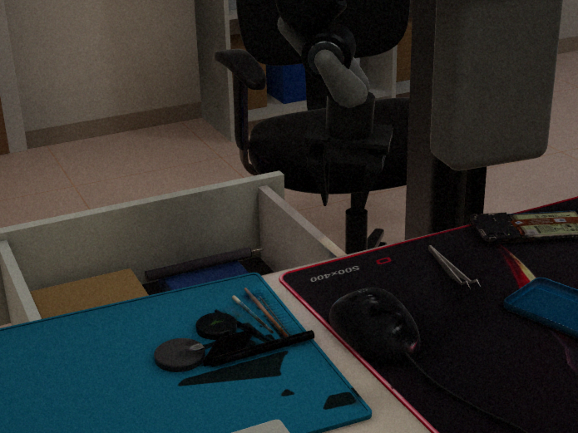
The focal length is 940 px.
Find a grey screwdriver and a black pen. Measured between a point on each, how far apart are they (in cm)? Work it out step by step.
Grey screwdriver: at (196, 263), depth ≈ 139.4 cm
Black pen: at (260, 346), depth ≈ 95.7 cm
Difference across the image ≈ 11.9 cm
Depth difference = 139.4 − 95.7 = 43.7 cm
Distance = √(difference across the image² + depth difference²) = √(11.9² + 43.7²) = 45.3 cm
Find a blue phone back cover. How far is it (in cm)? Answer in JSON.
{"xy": [534, 296], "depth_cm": 104.0}
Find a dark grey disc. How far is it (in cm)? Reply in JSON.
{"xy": [180, 351], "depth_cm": 95.7}
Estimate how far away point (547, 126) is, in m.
1.425
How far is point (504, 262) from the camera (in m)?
1.117
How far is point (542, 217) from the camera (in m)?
1.201
